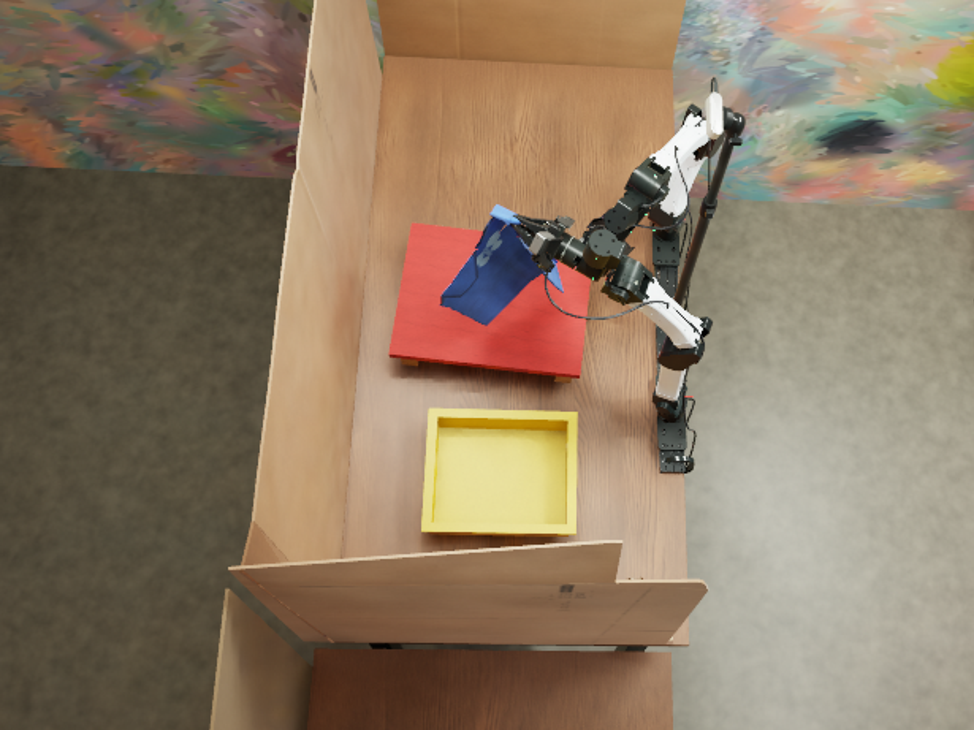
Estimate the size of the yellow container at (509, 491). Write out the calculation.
Actual span ≈ 35.1 cm
Edge pixels: (424, 471), (576, 474)
Span in the image = √((576 − 424)² + (474 − 471)²) = 152 px
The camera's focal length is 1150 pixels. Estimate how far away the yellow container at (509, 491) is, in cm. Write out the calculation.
Distance from the camera = focal length × actual span ÷ span in the image = 1150 × 35.1 ÷ 152 = 265.6 cm
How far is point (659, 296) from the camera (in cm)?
232.3
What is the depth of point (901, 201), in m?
3.978
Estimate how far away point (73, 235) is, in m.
3.713
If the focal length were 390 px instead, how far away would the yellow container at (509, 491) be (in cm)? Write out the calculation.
Distance from the camera = focal length × actual span ÷ span in the image = 390 × 35.1 ÷ 152 = 90.1 cm
